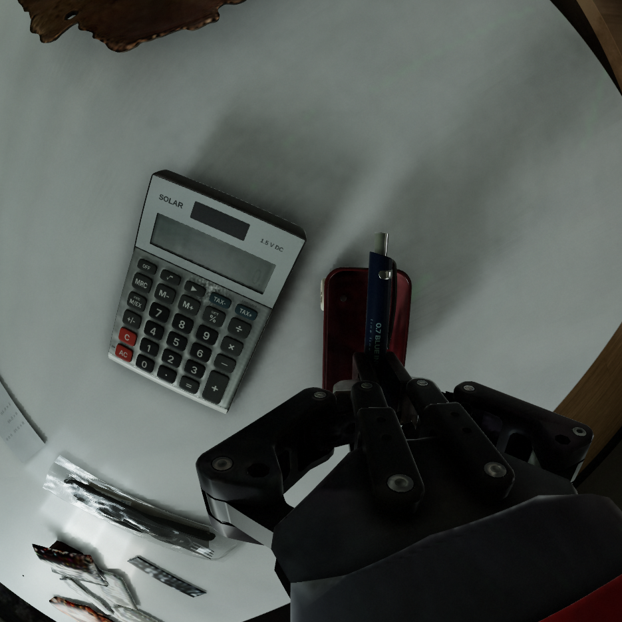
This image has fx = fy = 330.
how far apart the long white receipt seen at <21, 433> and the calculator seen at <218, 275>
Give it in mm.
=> 303 mm
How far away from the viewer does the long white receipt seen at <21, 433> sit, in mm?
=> 247 mm
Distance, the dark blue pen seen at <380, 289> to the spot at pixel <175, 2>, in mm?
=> 229 mm
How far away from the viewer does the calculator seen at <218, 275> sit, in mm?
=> 199 mm
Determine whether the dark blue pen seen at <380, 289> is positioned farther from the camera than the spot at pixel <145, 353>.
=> No
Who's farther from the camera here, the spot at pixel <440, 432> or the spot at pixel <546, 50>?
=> The spot at pixel <546, 50>
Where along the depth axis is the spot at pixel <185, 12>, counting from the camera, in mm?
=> 135 mm
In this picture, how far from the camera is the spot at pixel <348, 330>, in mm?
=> 203 mm
